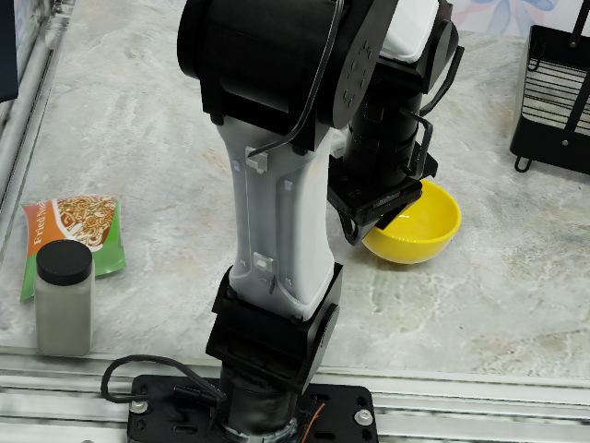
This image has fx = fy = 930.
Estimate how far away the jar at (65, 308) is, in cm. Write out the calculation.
Real size ~ 4.8 cm
Edges: (35, 308), (94, 308)
Size in pixels = 94 - 35 = 59 px
Distance from the camera = focal length * real size / size in pixels = 930 * 4.8 / 59 = 75.7 cm
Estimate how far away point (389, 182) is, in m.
0.814
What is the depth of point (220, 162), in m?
1.053
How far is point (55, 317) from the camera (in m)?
0.764
